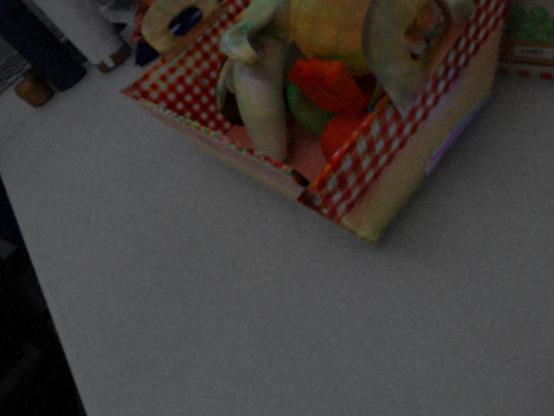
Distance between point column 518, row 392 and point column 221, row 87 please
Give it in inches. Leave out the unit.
10.9
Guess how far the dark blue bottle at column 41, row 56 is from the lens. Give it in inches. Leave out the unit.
30.3
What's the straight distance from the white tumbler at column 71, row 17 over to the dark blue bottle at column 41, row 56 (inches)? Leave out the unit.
5.2
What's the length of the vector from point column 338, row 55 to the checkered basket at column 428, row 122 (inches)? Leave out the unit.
2.8
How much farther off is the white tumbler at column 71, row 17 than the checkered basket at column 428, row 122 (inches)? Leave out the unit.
17.9
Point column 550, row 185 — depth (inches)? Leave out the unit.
9.1
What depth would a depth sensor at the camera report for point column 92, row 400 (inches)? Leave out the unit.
11.9
